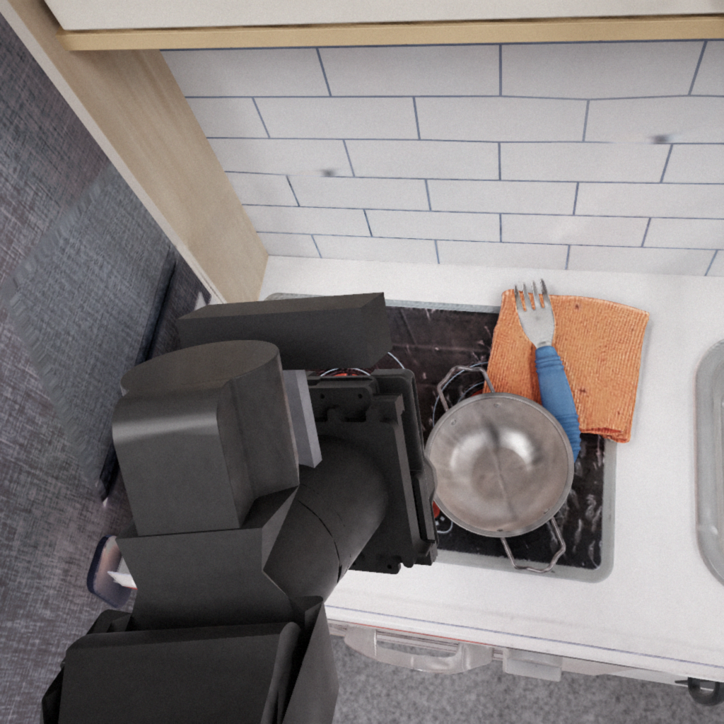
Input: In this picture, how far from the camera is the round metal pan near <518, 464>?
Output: 51.1 centimetres
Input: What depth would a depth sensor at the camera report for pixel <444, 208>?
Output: 52.2 centimetres
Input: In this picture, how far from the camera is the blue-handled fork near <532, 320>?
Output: 54.4 centimetres
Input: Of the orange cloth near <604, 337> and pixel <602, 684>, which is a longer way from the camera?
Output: Pixel <602, 684>
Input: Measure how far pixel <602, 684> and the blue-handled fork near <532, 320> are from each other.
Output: 70.3 centimetres
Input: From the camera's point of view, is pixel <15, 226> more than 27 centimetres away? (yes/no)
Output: Yes
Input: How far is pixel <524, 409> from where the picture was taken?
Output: 50.5 centimetres
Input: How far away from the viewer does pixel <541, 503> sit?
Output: 49.0 centimetres
